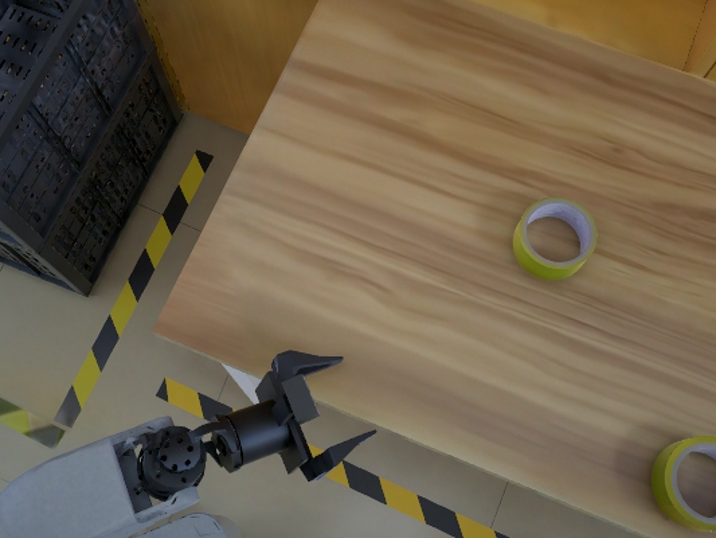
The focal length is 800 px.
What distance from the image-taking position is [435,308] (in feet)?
3.238

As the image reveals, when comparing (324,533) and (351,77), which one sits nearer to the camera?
(351,77)

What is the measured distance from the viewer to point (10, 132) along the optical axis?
4.184ft

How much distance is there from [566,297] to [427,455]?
2.525 ft

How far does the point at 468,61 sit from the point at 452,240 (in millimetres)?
264

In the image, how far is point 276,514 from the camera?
1.629 m

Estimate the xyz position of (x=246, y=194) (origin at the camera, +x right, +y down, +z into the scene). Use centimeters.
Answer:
(-14.5, -9.7, 103.6)

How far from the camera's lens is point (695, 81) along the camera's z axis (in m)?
1.087

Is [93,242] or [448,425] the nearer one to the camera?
[448,425]

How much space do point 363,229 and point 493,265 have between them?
0.171 metres

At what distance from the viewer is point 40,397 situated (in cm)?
170.5

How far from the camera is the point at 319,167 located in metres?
1.048

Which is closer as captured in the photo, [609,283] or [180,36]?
[609,283]

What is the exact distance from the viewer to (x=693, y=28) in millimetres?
1165

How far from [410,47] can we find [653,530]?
2.246ft

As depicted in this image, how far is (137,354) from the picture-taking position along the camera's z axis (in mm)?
1734

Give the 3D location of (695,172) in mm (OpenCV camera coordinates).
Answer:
(439, -125, 1044)

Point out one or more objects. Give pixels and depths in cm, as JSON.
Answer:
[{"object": "dark crate", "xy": [2, 148], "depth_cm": 127.0}]
